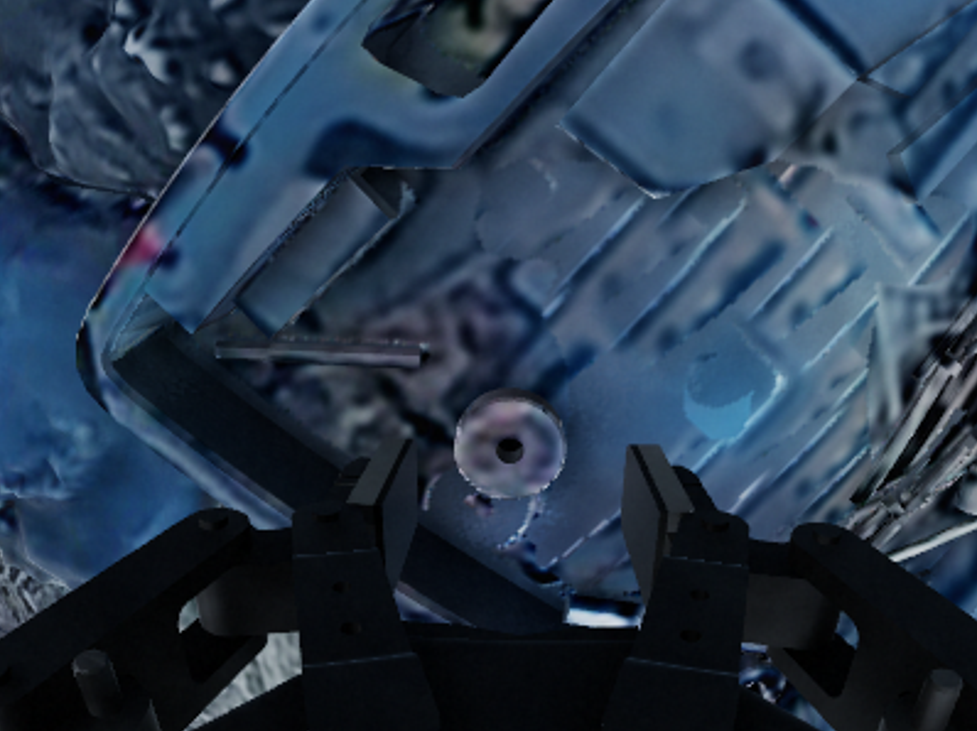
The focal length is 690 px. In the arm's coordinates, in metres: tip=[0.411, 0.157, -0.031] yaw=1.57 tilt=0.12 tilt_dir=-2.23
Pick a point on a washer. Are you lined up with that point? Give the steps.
Washer: at (514, 423)
Spot straight below the gripper: (535, 436)
Offset right in the image ≈ -0.006 m
Offset up in the image ≈ 0.004 m
Image right, in the arm's axes = (cos(yaw), sin(yaw)) = (cos(1.57), sin(1.57)) = (0.001, 1.000)
Image up, in the arm's axes = (-sin(yaw), cos(yaw)) = (-1.000, 0.001)
Move = offset right · image right + offset up · image up = -0.006 · (0.001, 1.000) + 0.004 · (-1.000, 0.001) = (-0.004, -0.006) m
Target = tip + move = (0.411, 0.157) + (-0.004, -0.006) = (0.407, 0.151) m
Length of the move = √((-0.004)² + (-0.006)²) = 0.007 m
Lined up (within 0.02 m)? 0.007 < 0.02, so yes
